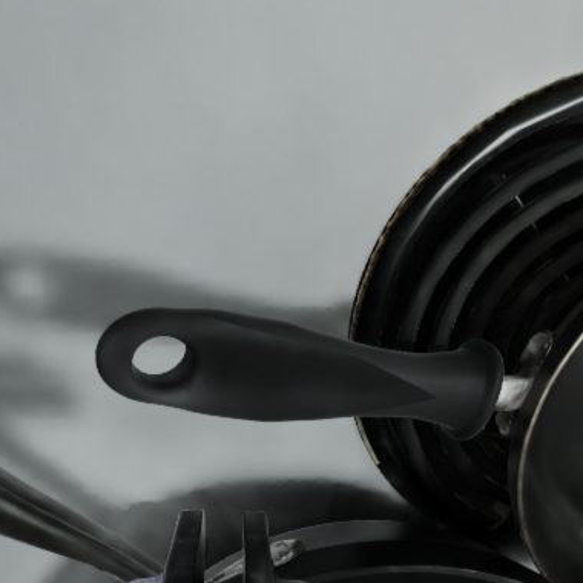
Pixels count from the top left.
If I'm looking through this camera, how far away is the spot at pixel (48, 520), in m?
It's about 0.154 m away.

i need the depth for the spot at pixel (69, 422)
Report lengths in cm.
It's roughly 23.6 cm from the lens.

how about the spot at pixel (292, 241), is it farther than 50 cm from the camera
No.

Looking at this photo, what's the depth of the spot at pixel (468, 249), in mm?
The camera is 284 mm from the spot at pixel (468, 249).

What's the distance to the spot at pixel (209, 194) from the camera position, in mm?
Roughly 220 mm from the viewpoint.

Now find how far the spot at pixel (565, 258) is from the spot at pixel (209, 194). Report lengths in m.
They're about 0.152 m apart.

